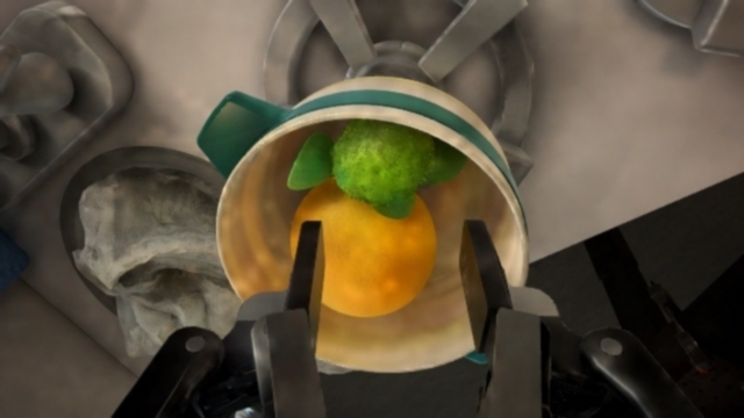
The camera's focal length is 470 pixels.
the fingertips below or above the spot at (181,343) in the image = Above.
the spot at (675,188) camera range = 0.239 metres.
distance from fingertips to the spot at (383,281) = 0.032 metres.
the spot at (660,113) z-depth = 0.222 metres.
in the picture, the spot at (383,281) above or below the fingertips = Below.
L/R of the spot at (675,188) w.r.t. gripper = Right.
